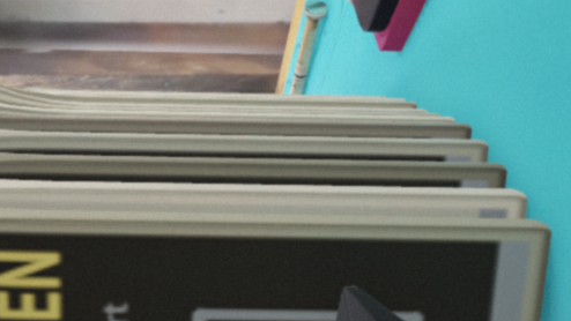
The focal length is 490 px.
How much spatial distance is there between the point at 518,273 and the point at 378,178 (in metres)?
0.040

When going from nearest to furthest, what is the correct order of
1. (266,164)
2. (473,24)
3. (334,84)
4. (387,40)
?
1. (266,164)
2. (473,24)
3. (387,40)
4. (334,84)

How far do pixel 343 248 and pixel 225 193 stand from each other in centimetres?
3.3

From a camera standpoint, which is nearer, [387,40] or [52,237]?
[52,237]

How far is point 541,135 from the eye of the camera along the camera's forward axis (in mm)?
144

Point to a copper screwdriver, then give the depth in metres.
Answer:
(312, 9), 0.318 metres

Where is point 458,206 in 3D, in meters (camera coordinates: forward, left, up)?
(0.145, -0.044, -0.012)

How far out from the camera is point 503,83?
0.158 metres

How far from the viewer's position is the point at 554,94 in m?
0.140

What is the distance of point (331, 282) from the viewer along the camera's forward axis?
130 mm

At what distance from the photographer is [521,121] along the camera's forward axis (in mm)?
151

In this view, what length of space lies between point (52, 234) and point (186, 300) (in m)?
0.038

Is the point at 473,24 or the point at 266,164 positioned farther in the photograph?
the point at 473,24

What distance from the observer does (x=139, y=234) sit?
0.118 m

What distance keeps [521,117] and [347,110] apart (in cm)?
5.9

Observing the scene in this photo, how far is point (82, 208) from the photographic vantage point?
12.3 centimetres

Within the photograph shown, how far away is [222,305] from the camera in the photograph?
0.411 ft

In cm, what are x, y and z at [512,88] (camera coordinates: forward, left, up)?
(15.5, -6.2, 2.1)
